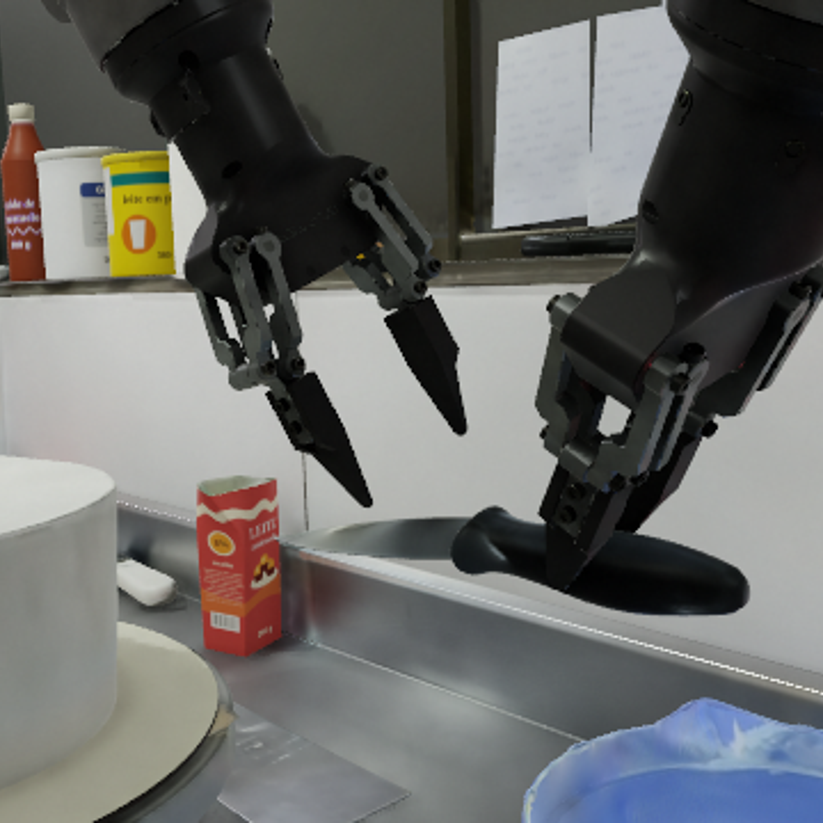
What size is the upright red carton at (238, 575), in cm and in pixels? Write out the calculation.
Actual span ≈ 15.1 cm
Edges: (236, 475), (241, 655)
Span in pixels = √((241 - 236)² + (655 - 475)²) = 180 px
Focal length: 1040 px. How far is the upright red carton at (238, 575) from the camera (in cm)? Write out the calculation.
Distance from the camera = focal length × actual span / span in pixels = 1040 × 15.1 / 180 = 87.2 cm
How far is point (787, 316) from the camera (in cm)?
29.2
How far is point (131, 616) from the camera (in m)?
0.955
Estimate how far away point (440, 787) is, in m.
0.618
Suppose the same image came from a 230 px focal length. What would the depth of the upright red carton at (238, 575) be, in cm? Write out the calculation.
Distance from the camera = focal length × actual span / span in pixels = 230 × 15.1 / 180 = 19.3 cm
